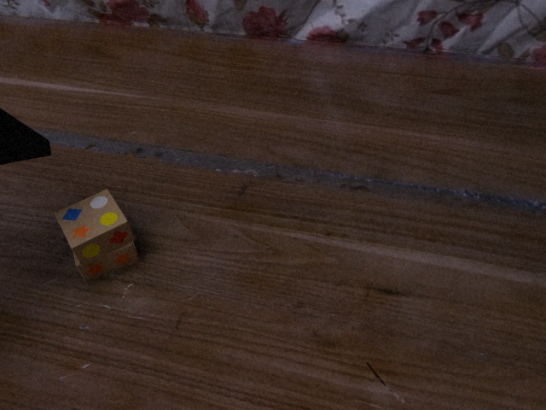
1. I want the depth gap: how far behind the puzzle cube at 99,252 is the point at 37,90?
Roughly 24.7 cm farther from the camera.
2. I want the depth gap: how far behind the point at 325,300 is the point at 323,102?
Roughly 19.1 cm farther from the camera.
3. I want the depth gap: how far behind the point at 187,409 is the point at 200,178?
Roughly 16.9 cm farther from the camera.
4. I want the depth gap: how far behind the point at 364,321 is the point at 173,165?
Roughly 14.9 cm farther from the camera.
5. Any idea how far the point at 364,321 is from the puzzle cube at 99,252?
Close to 22.7 cm.
